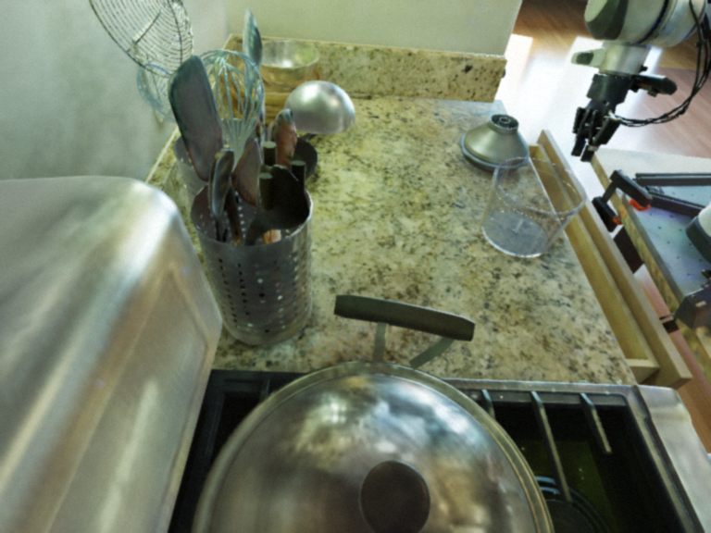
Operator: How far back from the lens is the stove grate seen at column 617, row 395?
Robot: Approximately 487 millimeters.
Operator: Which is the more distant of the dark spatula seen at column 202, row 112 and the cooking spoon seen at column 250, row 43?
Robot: The cooking spoon.
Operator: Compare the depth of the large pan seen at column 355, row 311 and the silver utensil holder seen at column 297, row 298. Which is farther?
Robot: The silver utensil holder.
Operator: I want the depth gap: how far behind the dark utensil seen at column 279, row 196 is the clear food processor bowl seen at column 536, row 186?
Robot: Approximately 401 millimeters.
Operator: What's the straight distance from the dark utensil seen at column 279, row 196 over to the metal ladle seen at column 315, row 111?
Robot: Approximately 223 millimeters.
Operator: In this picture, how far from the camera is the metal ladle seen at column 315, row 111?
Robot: Approximately 471 millimeters.
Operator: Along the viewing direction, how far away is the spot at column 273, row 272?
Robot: Approximately 421 millimeters.
